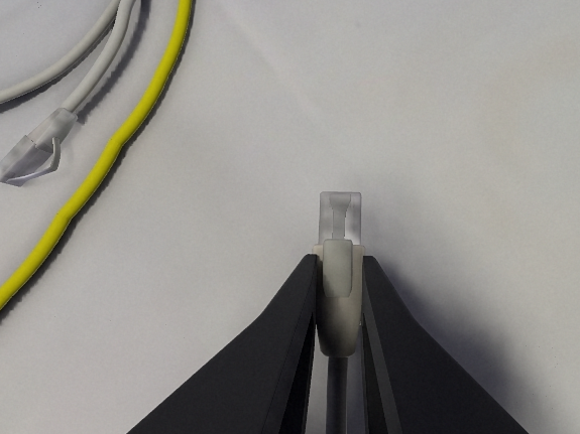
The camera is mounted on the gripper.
Must the end effector translate rightward to align with the white network cable at [70, 101]? Nope
Measure the sideways offset of the clear lead plug at [10, 167] from the jaws. (in centimetres) Tell me briefly. It's 13.8 cm to the left.
Give the lateral move that would center the gripper on the yellow network cable at [25, 275]. (in centimetres) Tell me briefly. Looks like 12.9 cm to the left.
Tell me the distance from the viewpoint to the yellow network cable at [25, 275]. (in centimetres) Tell me briefly. 16.2 cm.
Forward distance along the tool axis, fingertips to the clear lead plug at [10, 167]? (in centimetres) Tell me briefly. About 6.3 cm along the axis.
